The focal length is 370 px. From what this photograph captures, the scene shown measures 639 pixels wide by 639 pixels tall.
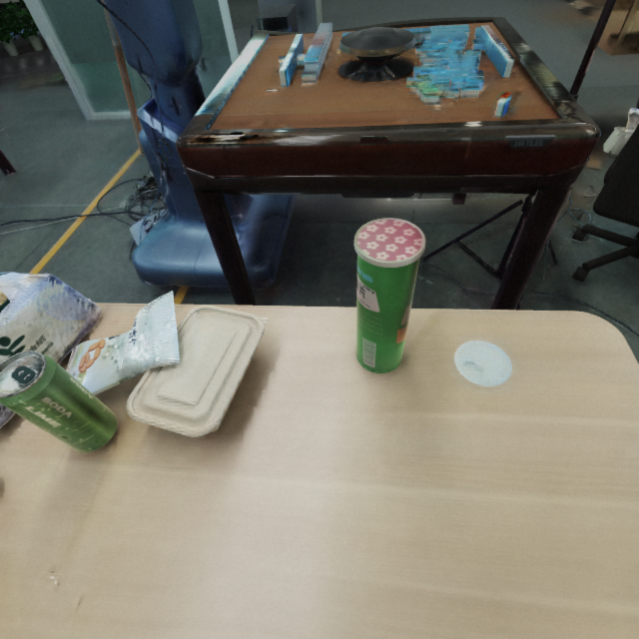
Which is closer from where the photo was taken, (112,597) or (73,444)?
(112,597)

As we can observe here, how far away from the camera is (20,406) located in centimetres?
36.4

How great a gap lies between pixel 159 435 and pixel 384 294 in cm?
33.3

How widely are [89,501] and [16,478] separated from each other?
10.7cm

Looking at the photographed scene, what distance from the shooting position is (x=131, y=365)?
0.475 metres

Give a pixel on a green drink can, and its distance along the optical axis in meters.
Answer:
[37,386], 0.365 meters

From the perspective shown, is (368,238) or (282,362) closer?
(368,238)

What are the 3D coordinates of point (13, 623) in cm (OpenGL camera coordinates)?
(-29.7, -29.5, -36.2)

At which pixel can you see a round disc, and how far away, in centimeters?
(494,362), 50.3 centimeters

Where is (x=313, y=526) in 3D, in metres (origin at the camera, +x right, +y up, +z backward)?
(-0.007, -0.219, -0.395)

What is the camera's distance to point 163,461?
452mm

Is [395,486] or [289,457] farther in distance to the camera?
[289,457]

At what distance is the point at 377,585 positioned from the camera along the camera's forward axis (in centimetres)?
35.9

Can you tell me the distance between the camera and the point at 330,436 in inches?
17.95

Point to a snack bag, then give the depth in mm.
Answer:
(97, 372), 503 mm

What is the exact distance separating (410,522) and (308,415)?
0.166 meters

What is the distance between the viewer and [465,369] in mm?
499

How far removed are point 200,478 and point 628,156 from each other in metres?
1.462

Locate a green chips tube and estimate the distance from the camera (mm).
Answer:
(375, 313), 416 mm

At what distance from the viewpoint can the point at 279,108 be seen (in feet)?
3.353

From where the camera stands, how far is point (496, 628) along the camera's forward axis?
333 millimetres
